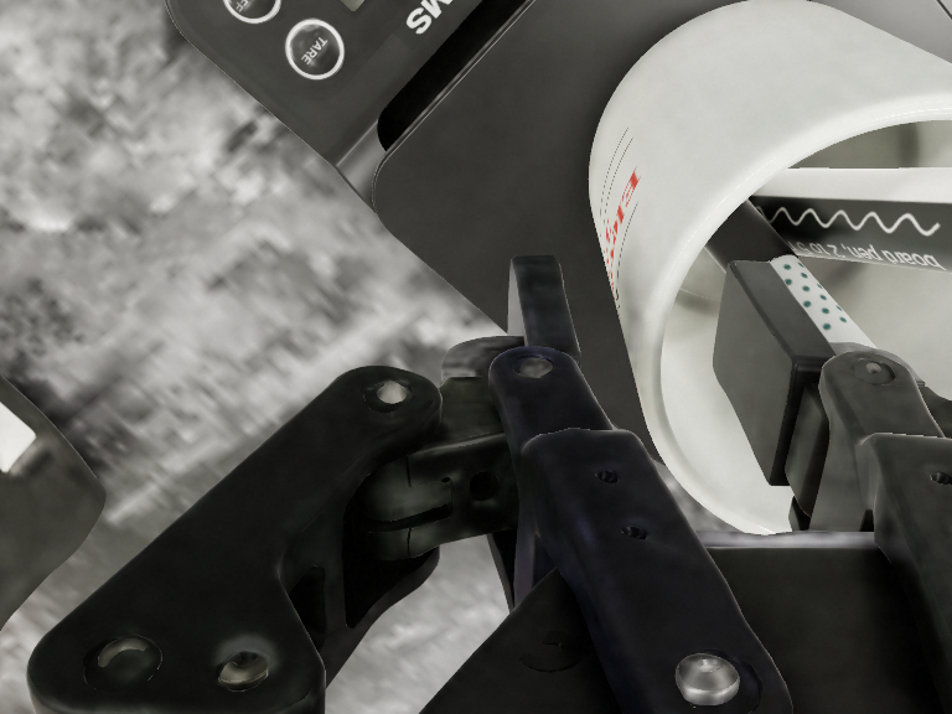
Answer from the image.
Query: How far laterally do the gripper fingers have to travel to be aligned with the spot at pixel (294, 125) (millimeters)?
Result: left 72 millimeters
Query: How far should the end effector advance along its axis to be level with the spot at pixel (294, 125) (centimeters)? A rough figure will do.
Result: 9 centimeters
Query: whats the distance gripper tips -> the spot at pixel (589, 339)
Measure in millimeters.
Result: 89 millimeters
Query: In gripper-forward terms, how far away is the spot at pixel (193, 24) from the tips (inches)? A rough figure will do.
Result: 4 inches
